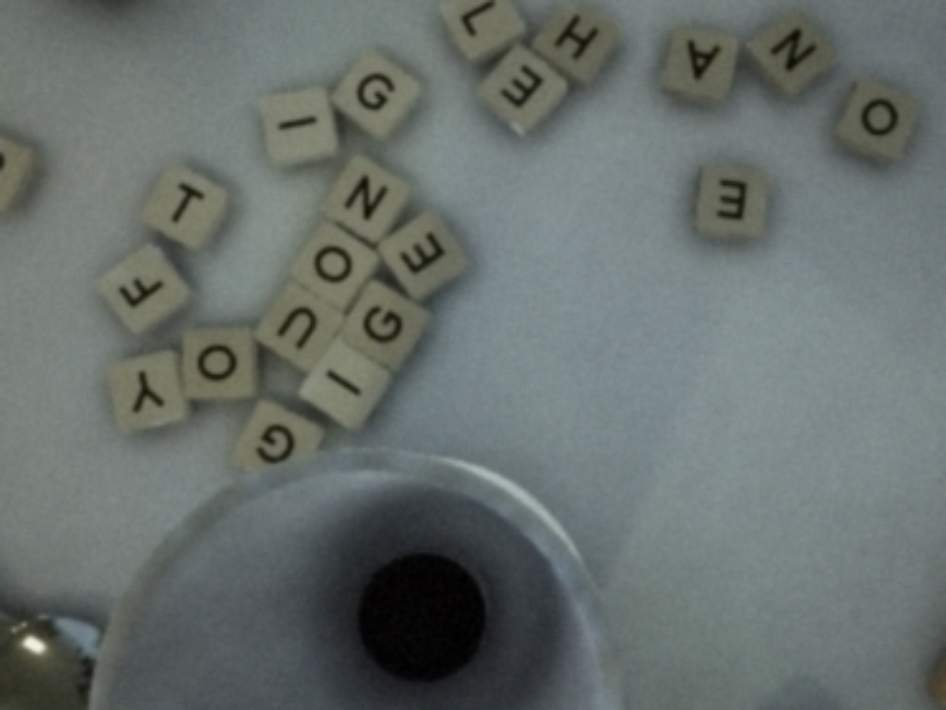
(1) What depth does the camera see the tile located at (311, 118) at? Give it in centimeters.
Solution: about 22.0 centimeters
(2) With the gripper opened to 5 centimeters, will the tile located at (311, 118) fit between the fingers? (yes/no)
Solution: yes
